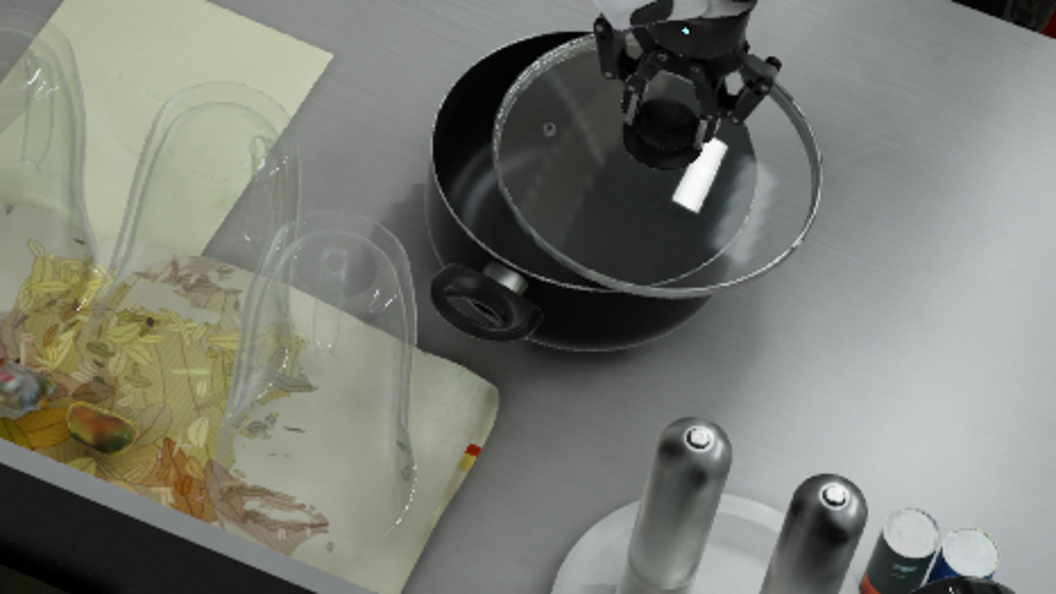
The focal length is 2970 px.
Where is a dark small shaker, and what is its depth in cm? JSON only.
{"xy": [898, 549], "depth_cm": 203.0}
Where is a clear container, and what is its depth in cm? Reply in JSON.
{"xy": [28, 241], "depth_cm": 209.2}
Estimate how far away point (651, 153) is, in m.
2.150
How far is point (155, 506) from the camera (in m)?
1.972
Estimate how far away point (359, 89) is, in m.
2.339
